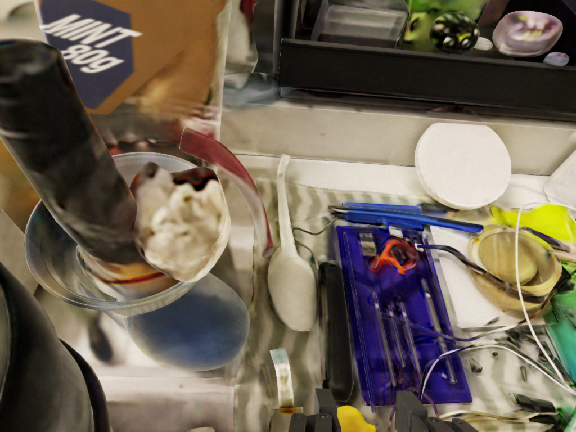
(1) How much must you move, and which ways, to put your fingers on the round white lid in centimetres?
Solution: Seen from the gripper's frame, the fingertips reach the round white lid by moving 10.9cm to the right, 13.5cm up and 12.5cm forward.
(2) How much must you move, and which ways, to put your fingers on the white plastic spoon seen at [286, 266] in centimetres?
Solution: Seen from the gripper's frame, the fingertips reach the white plastic spoon by moving 3.4cm to the left, 6.0cm up and 8.9cm forward.
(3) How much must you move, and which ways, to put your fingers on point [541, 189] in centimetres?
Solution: Seen from the gripper's frame, the fingertips reach point [541, 189] by moving 21.7cm to the right, 12.4cm up and 17.3cm forward.
